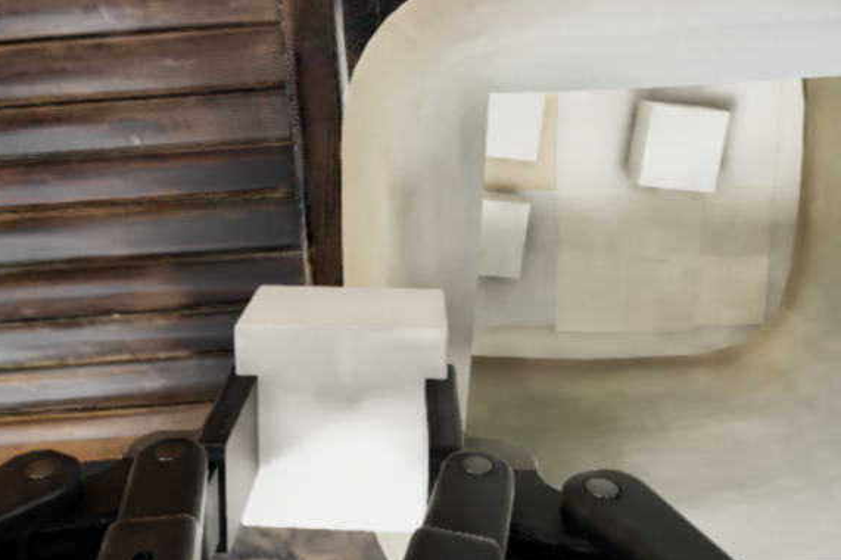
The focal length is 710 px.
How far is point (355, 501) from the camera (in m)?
0.154
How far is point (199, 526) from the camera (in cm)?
10.0
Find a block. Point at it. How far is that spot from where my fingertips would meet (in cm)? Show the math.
Where the fingertips would meet: at (345, 400), depth ≈ 16.2 cm
Block: at (320, 380), depth ≈ 14.9 cm
Ahead = object depth − fingertip depth = 14.9 − 16.2 = -1.3 cm
Right of the fingertips ≈ -0.5 cm
Down from the fingertips ≈ -0.8 cm
Distance = √(ahead² + right² + down²) = √((-1.3)² + (-0.5)² + (-0.8)²) = 1.6 cm
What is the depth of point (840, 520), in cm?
30.7
